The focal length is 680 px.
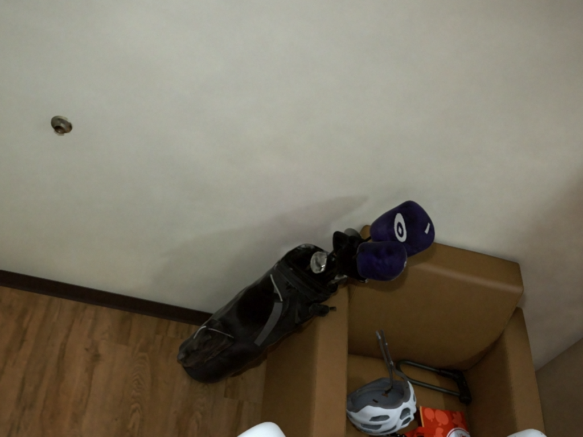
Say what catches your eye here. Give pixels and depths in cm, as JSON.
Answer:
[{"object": "golf club", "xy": [317, 257], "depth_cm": 203.3}, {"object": "golf bag", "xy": [216, 350], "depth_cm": 242.6}, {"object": "white bike helmet", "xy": [401, 408], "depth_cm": 202.2}]

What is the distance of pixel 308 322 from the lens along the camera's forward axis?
86.41 inches

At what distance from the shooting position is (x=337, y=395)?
1.971 metres

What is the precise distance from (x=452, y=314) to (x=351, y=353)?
399 millimetres

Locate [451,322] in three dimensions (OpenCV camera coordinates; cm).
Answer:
(52.8, 34.6, 225.7)

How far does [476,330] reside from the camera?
2283mm

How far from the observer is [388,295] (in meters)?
2.191

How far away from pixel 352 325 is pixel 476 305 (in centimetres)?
41.1

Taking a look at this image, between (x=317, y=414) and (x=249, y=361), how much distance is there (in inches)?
23.88

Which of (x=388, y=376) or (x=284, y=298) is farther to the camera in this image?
(x=388, y=376)

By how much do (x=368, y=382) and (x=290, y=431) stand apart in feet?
1.198

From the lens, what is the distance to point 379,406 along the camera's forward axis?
2025mm

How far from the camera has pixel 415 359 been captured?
7.862ft

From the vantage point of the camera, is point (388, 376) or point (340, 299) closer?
point (340, 299)

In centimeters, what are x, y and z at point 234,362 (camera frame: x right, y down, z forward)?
(-20.5, 52.0, 246.6)

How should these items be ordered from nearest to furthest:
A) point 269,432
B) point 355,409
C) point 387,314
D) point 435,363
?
point 269,432 < point 355,409 < point 387,314 < point 435,363

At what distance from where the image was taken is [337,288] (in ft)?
6.942

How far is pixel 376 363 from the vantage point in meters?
2.372
